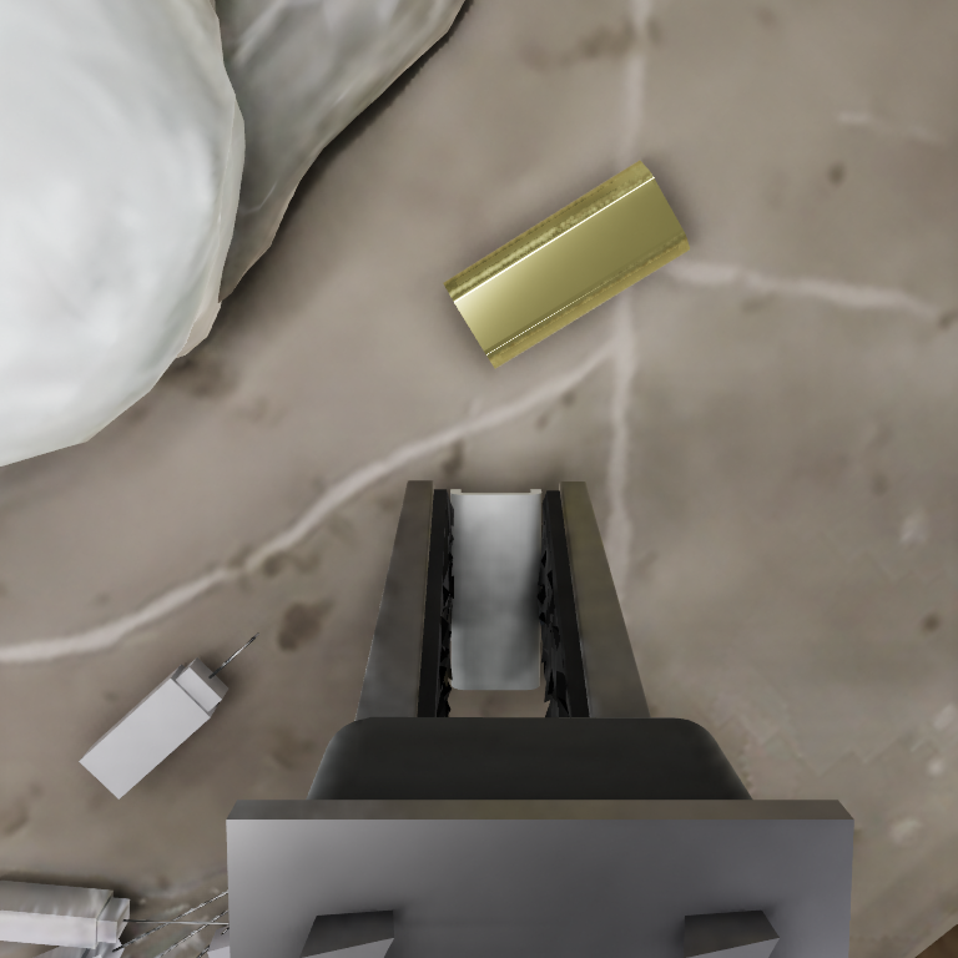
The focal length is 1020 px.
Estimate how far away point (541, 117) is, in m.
0.172
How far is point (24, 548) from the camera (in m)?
0.185
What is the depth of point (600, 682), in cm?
11.6
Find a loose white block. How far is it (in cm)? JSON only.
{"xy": [62, 918], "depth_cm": 18.8}
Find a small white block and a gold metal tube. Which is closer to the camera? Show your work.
Small white block: pixel (170, 722), depth ≈ 18.3 cm
Gold metal tube: pixel (638, 241), depth ≈ 16.3 cm
Depths: 16.3 < 18.3
Answer: gold metal tube
